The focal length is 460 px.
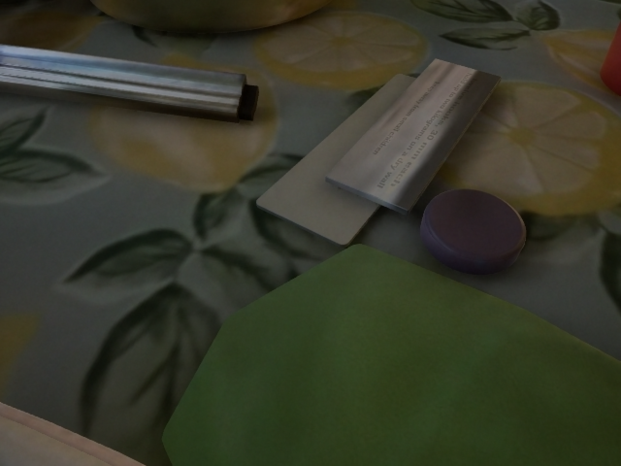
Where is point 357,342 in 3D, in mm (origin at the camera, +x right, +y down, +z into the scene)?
(11, 26, 107)

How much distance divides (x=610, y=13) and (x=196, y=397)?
27.0 cm

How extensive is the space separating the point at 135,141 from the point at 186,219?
46 mm

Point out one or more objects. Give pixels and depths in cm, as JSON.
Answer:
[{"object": "small purple disc", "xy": [471, 235], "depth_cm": 12.2}, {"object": "flat rectangular packet", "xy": [394, 148], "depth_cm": 15.0}]

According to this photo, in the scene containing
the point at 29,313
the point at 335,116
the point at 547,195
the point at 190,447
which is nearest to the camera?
the point at 190,447

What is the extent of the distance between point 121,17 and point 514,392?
228mm

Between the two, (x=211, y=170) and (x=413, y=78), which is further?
(x=413, y=78)

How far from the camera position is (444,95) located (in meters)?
0.17

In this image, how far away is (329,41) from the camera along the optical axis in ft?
0.70

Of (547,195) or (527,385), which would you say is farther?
(547,195)

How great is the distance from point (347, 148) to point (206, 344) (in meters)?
0.08

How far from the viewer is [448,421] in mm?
94

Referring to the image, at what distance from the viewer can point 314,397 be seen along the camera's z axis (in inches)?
3.86

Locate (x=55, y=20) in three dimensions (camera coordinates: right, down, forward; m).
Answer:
(-0.128, -0.107, 0.229)

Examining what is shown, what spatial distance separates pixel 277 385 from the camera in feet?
0.33

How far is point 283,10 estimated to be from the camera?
0.22 metres

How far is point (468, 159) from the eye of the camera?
0.16 m

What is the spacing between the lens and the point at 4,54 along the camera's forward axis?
0.18 m
